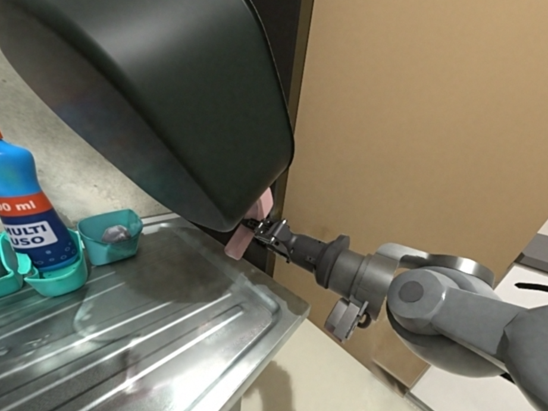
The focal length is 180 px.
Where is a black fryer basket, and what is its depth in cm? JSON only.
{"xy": [196, 90], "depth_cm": 12.1}
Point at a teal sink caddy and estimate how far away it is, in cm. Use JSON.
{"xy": [106, 252], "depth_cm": 38.5}
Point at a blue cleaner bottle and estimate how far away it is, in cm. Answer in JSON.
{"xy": [1, 169], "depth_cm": 26.1}
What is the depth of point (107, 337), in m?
0.26
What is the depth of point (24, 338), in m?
0.24
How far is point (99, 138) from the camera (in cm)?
18.0
